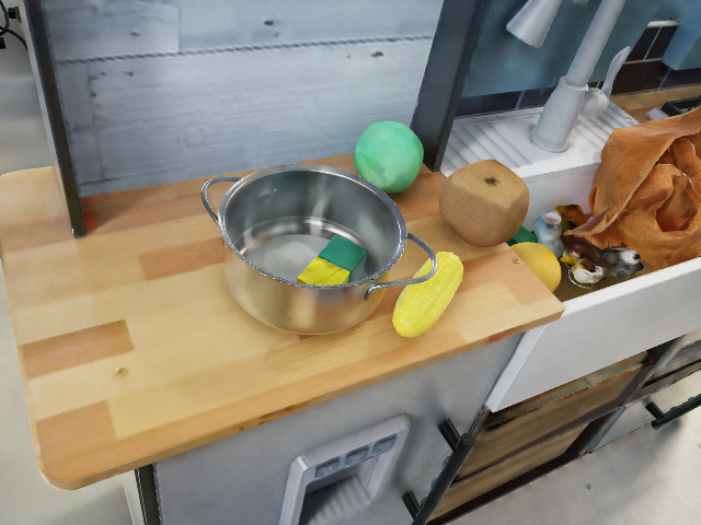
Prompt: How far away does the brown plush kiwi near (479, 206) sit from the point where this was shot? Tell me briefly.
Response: The depth is 50.3 centimeters.

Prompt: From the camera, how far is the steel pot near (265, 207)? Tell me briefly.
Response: The depth is 49.1 centimeters.

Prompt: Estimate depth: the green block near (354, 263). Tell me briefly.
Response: About 45.4 centimeters.

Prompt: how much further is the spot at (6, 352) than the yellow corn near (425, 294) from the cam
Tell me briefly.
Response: About 59.9 centimeters.

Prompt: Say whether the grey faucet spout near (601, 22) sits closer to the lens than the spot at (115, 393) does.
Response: No.

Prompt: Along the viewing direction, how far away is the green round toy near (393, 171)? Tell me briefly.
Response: Around 54.5 centimeters.

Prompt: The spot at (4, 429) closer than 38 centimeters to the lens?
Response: No.

